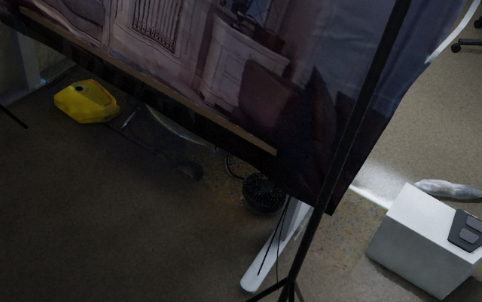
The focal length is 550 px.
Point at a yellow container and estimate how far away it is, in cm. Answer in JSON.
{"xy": [88, 105], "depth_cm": 253.5}
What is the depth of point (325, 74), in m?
1.20
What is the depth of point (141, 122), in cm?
260.9
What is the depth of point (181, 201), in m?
2.34
